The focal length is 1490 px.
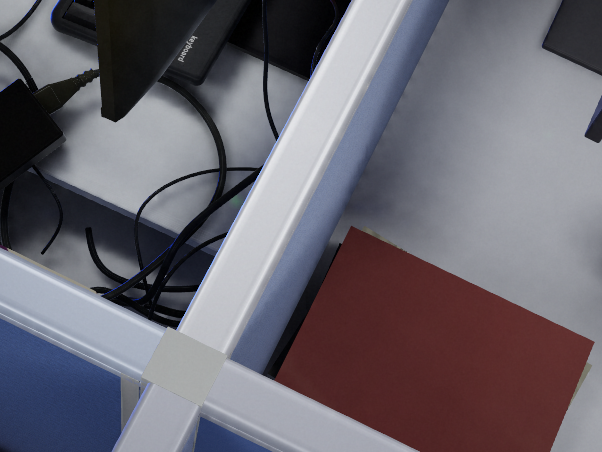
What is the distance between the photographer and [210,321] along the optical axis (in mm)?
812

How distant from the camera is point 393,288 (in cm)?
126.7

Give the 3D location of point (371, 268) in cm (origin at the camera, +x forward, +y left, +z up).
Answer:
(127.1, -6.0, -3.6)

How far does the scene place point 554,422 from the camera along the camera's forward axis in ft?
4.064

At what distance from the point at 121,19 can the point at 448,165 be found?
459 mm

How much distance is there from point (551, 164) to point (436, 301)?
205mm

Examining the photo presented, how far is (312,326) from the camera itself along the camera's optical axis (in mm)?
1247

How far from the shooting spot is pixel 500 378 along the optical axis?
1248 mm

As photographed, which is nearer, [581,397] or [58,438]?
[58,438]

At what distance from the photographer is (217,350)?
806mm

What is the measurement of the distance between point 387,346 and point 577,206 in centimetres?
25.0

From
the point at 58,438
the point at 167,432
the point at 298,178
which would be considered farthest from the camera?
the point at 58,438

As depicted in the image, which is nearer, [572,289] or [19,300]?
[19,300]

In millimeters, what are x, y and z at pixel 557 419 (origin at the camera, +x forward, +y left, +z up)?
(1240, -214, -161)

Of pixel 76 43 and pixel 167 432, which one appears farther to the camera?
pixel 76 43

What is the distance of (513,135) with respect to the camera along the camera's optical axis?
139.0 cm

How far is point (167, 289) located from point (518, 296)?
31.4 cm

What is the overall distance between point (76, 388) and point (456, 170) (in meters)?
0.577

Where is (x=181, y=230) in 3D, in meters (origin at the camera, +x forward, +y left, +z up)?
(1.262, 0.101, -0.004)

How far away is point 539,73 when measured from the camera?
1.418m

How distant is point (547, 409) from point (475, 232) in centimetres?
18.8

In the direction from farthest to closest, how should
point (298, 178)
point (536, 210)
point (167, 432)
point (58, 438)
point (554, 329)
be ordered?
point (536, 210) > point (554, 329) > point (58, 438) > point (298, 178) > point (167, 432)

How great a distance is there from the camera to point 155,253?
1309 millimetres
